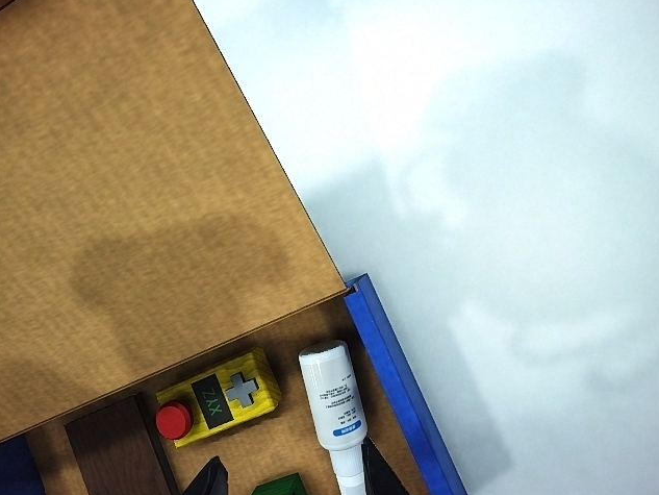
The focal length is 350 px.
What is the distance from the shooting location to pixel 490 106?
0.209 m

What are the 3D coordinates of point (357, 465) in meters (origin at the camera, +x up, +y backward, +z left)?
(-0.121, -0.195, -0.016)

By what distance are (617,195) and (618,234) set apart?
0.073ft

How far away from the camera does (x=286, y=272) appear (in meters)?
0.145

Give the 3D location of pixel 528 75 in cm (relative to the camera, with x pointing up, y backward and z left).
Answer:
(10.1, -20.5, -11.6)

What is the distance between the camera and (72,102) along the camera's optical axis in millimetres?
121

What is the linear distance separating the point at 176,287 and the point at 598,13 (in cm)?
26.8

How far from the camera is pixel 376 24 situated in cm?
22.1

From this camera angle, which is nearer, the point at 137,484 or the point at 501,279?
the point at 501,279

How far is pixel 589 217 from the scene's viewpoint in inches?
7.84

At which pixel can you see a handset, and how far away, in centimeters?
(232, 390), 21.0 centimeters

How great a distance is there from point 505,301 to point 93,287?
211mm

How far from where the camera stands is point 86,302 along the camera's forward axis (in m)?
0.150

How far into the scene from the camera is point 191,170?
0.130 meters

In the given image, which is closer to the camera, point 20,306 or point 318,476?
point 20,306

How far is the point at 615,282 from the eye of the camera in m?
0.197

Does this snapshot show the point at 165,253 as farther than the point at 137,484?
No

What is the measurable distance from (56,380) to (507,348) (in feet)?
0.774
